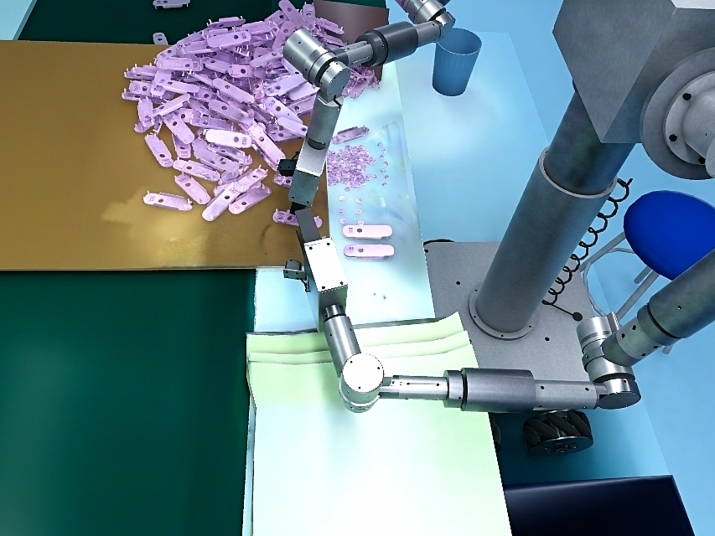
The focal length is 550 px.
[request] Judging from the image, how far is the lilac plastic strip at (214, 208) from the pink button at (343, 172), in cm? Return JSON.
[reply] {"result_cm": 28}
[request] Judging from the image, how far is the spot at pixel (557, 322) from the spot at pixel (691, 168), in cm? Return JSON.
[reply] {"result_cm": 86}
[request] Judging from the image, how far is the spot at pixel (63, 167) from the spot at pixel (536, 203), in cm? Return JSON.
[reply] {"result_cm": 96}
[request] Judging from the image, how far is the spot at pixel (320, 460) from the spot at pixel (649, 345), in cm? Return JSON.
[reply] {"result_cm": 48}
[request] If I'm looking through this camera, how far away is the lilac plastic strip at (214, 208), in cm? Return JSON.
[reply] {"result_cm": 107}
[request] 150 cm — is the pink button at (343, 172) closer than that to the camera? Return JSON.
[reply] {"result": true}
